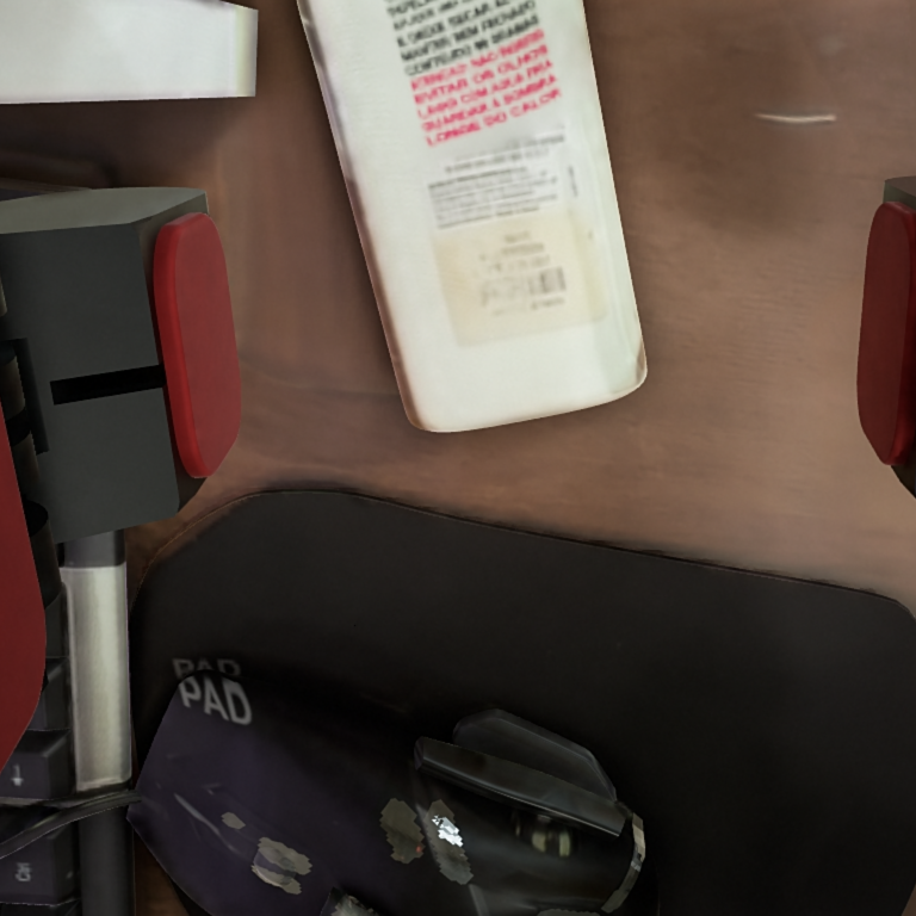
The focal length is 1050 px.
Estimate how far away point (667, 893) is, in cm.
27.5
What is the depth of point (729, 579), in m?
0.244
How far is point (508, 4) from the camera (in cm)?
18.1
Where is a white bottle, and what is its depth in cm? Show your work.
Location: (420, 91)
Edges: (355, 220), (611, 175)
Size in the image = √((611 − 355)² + (220 − 175)²) = 260 px
True size ≈ 4.9 cm
Distance from the camera = focal length × true size / size in the image = 1050 × 4.9 / 260 = 19.8 cm
